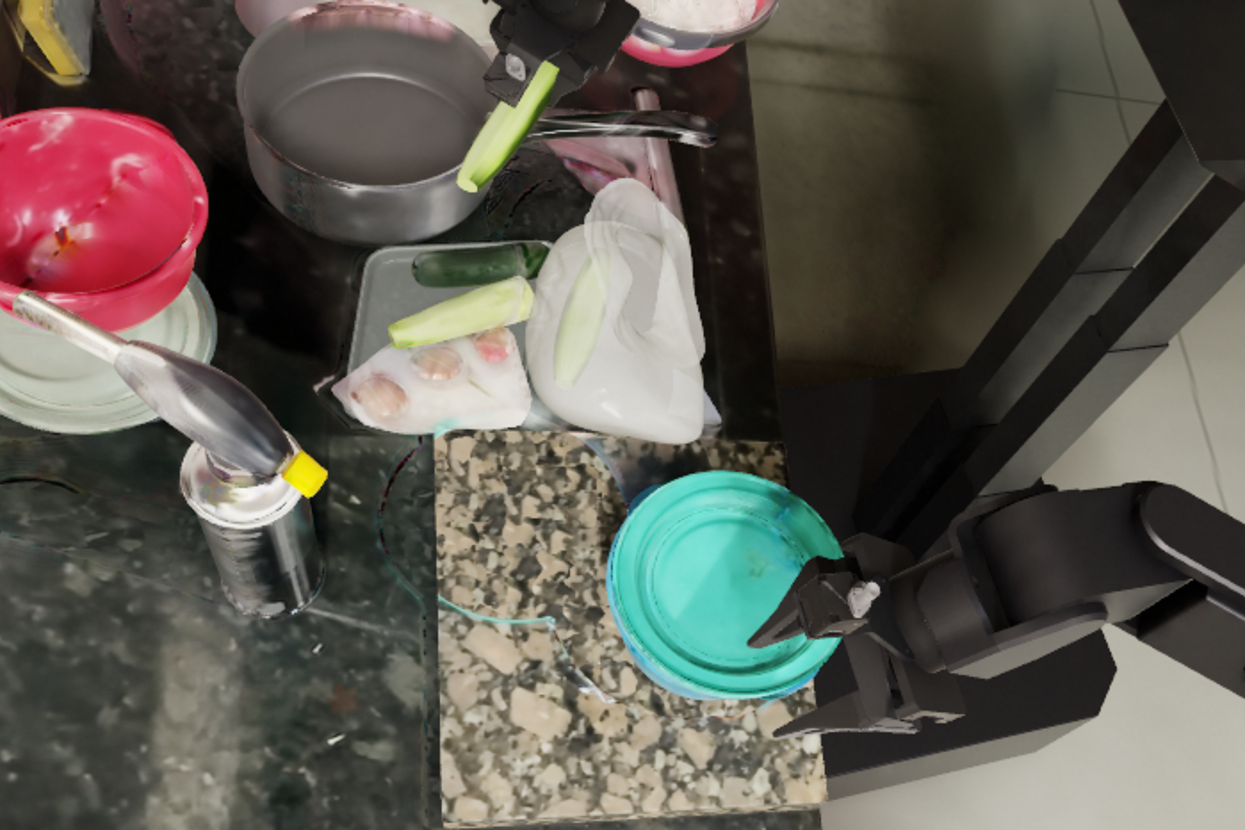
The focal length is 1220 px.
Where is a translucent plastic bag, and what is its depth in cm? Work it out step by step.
Position in the image: (617, 358)
Edge pixels: (591, 208), (632, 438)
Size in pixels = √((632 - 591)² + (438 - 208)²) = 234 px
Real size ≈ 18.4 cm
Distance = focal length × real size / size in pixels = 1220 × 18.4 / 234 = 95.9 cm
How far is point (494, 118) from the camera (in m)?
0.95
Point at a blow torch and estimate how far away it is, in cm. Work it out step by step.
Position in the image: (246, 531)
Edge pixels: (208, 543), (309, 501)
Size in pixels = √((309 - 208)² + (543 - 501)²) = 109 px
Real size ≈ 7.0 cm
Distance = focal length × real size / size in pixels = 1220 × 7.0 / 109 = 78.3 cm
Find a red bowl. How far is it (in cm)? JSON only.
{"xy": [125, 244], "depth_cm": 94.9}
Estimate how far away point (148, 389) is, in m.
0.69
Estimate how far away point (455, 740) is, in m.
0.88
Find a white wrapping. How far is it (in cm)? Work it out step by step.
Position in the image: (444, 401)
Edge pixels: (342, 401), (525, 374)
Size in pixels = √((525 - 342)² + (401 - 374)²) = 185 px
Real size ≈ 15.0 cm
Distance = focal length × real size / size in pixels = 1220 × 15.0 / 185 = 98.9 cm
